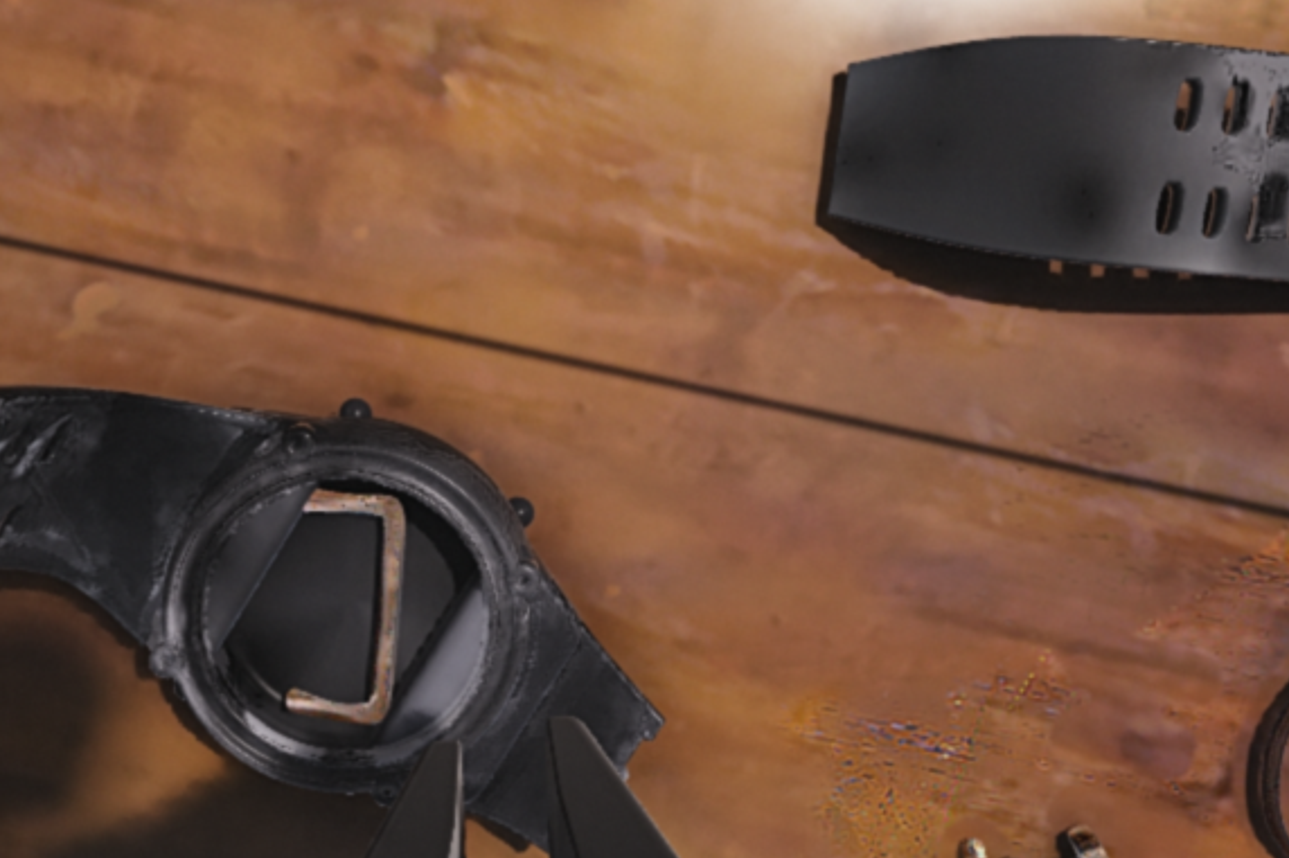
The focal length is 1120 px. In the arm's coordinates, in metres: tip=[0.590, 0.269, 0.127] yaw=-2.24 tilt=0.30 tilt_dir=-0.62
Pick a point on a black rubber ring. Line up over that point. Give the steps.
Black rubber ring: pixel (1272, 784)
Going straight down, the gripper lands at: (502, 658)
Error right in the image ≈ 0.105 m
Error up in the image ≈ -0.027 m
Image right, in the arm's axes = (cos(yaw), sin(yaw)) = (cos(-2.24), sin(-2.24)) = (-0.620, -0.784)
Image up, in the arm's axes = (-sin(yaw), cos(yaw)) = (0.784, -0.620)
Move = error right × image right + error up × image up = 0.105 × (-0.620, -0.784) + (-0.027) × (0.784, -0.620) = (-0.086, -0.066) m
Target = tip + move = (0.590, 0.269) + (-0.086, -0.066) = (0.504, 0.203) m
Distance to move = √((-0.086)² + (-0.066)²) = 0.108 m
Lined up before moving (within 0.02 m)? 0.108 ≥ 0.02, so no
